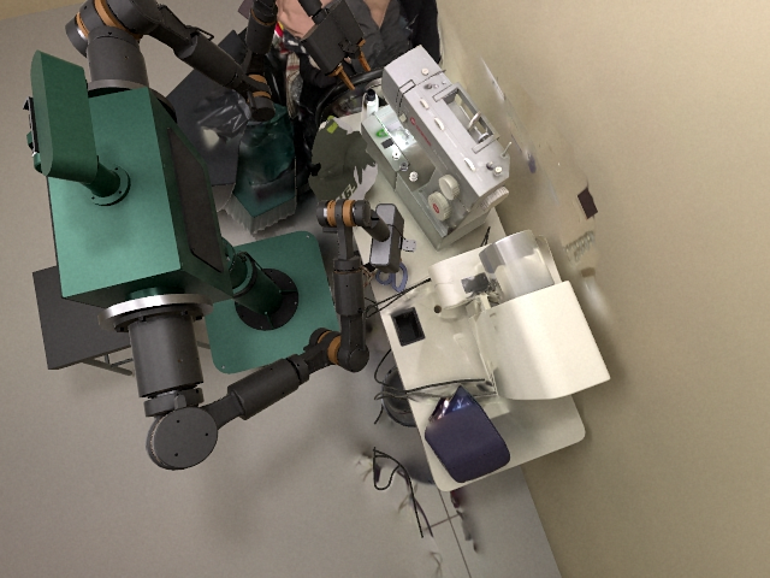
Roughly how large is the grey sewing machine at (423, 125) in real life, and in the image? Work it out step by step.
Physical size: about 40.3 cm
Edge pixels: (383, 69), (487, 216)
Size in pixels = sqrt((487 - 383)^2 + (216 - 69)^2) = 180 px
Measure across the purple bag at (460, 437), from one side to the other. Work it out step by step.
Physical size: about 16.2 cm
Edge pixels: (435, 455), (489, 419)
Size in pixels = sqrt((489 - 435)^2 + (455 - 419)^2) = 65 px
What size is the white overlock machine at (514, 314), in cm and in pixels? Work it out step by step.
Physical size: about 34.0 cm
Edge pixels: (485, 245), (551, 399)
Size in pixels = sqrt((551 - 485)^2 + (399 - 245)^2) = 168 px
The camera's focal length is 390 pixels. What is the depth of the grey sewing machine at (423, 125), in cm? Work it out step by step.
Depth = focal length * physical size / size in pixels = 390 * 40.3 / 180 = 87.3 cm
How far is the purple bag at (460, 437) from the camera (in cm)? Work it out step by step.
Depth = focal length * physical size / size in pixels = 390 * 16.2 / 65 = 97.2 cm
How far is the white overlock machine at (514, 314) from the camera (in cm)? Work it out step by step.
Depth = focal length * physical size / size in pixels = 390 * 34.0 / 168 = 78.9 cm
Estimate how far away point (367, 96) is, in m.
1.055
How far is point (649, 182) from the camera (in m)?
0.623
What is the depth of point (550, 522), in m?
1.551
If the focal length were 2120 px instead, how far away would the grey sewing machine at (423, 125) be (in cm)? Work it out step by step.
Depth = focal length * physical size / size in pixels = 2120 * 40.3 / 180 = 474.6 cm
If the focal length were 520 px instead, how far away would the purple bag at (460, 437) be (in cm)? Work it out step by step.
Depth = focal length * physical size / size in pixels = 520 * 16.2 / 65 = 129.6 cm
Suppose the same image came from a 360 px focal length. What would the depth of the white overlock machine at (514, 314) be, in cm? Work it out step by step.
Depth = focal length * physical size / size in pixels = 360 * 34.0 / 168 = 72.9 cm
